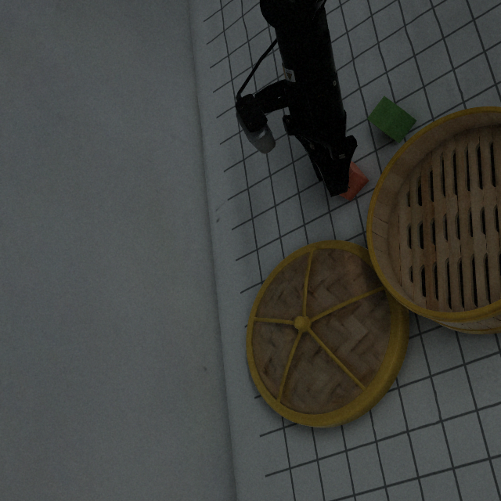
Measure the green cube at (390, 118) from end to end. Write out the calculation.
Physical size ≈ 4.9 cm
Edges: (375, 107), (408, 132)
Apparent size = √((408 - 375)² + (132 - 107)²) = 41 px
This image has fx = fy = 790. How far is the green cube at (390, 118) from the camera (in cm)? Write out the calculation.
Distance = focal length · physical size / apparent size = 790 · 4.9 / 41 = 94.4 cm
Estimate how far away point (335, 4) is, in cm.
106.9
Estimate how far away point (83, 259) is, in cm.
90.4
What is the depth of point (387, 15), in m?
1.001
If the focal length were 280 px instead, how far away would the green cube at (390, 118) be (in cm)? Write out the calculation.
Distance = focal length · physical size / apparent size = 280 · 4.9 / 41 = 33.5 cm
